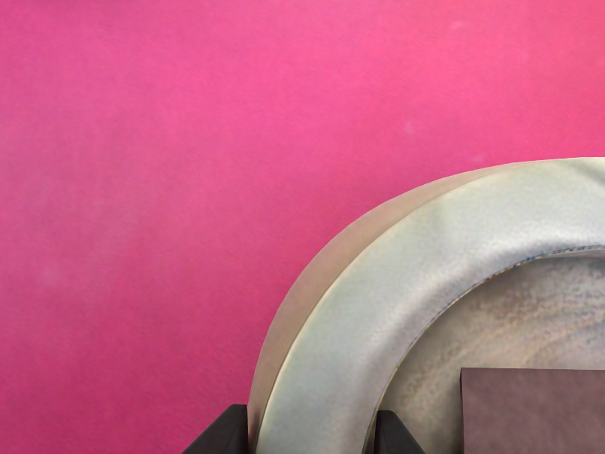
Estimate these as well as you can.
For the spot at (240, 85) versus the spot at (560, 322), the deeper object is the spot at (240, 85).
The straight-line distance between the spot at (238, 281) and the spot at (468, 165) is 11.1 centimetres.
In the real scene, the spot at (240, 85) and the spot at (232, 116) are separated by 1.5 centimetres, point to point.
By my estimate, the spot at (238, 281) is 23.7 centimetres from the camera.
The camera is separated from the spot at (331, 200) by 24.0 centimetres.
